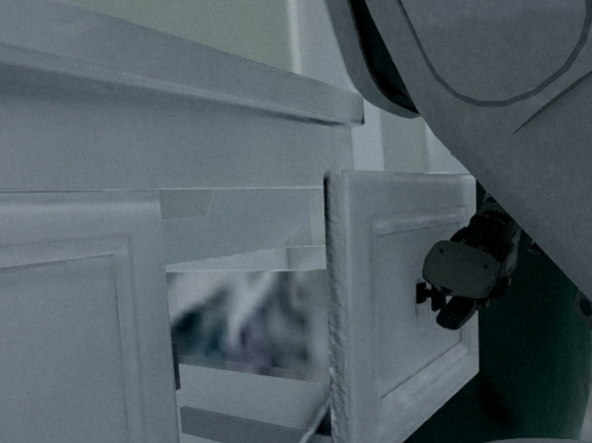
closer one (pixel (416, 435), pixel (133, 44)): Pixel (133, 44)
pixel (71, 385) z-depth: 40.4cm
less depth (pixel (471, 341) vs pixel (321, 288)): Pixel (321, 288)
